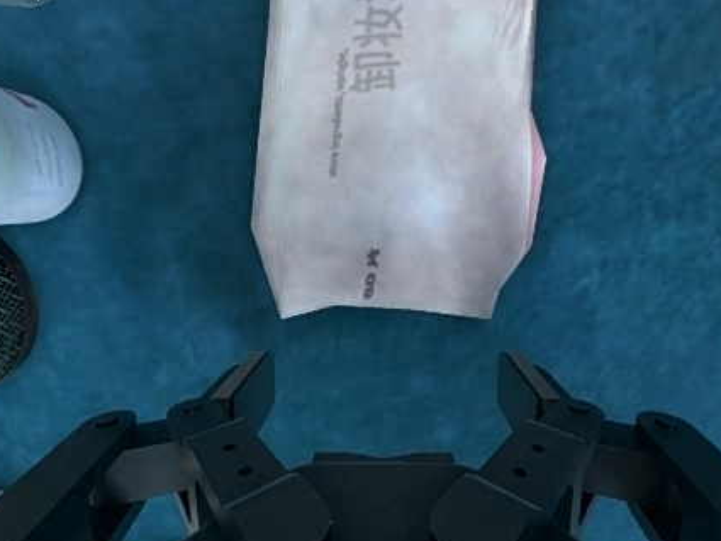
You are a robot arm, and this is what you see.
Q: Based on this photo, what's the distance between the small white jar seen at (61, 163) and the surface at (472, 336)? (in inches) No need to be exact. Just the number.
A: 7
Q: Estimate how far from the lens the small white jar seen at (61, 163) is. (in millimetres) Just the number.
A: 152
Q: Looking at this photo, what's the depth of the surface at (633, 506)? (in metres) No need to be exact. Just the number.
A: 0.09
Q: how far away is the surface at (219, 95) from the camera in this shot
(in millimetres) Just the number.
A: 155
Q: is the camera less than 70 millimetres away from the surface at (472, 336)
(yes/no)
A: No
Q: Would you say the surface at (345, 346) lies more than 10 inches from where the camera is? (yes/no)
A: No
